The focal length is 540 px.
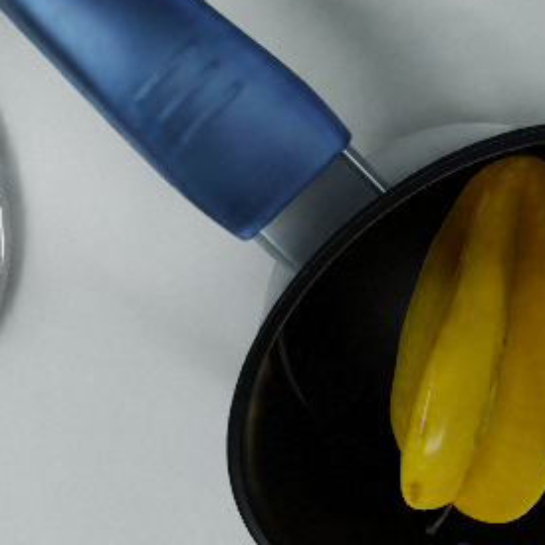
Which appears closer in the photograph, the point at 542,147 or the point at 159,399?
the point at 542,147

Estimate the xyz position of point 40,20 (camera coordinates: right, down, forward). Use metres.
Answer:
(-0.045, -0.046, 0.088)

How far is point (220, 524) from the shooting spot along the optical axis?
25.4 cm

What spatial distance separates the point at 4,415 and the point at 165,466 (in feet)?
0.27

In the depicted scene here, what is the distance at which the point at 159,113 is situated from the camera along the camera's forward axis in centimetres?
9.9

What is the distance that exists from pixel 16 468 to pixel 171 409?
3.93 inches

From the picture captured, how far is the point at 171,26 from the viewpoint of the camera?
0.296 feet

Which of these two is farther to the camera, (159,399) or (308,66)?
(159,399)

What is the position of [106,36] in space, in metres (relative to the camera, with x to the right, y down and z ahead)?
(-0.031, -0.042, 0.089)

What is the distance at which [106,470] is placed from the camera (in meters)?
0.24

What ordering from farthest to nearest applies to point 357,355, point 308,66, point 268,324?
point 357,355
point 308,66
point 268,324

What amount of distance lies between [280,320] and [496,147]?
0.200ft

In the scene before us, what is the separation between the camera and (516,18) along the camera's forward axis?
0.17 meters

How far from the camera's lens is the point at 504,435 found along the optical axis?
0.16 metres

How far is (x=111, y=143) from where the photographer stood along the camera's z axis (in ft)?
0.64

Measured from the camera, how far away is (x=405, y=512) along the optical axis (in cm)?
21.0

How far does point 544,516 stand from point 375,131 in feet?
0.57
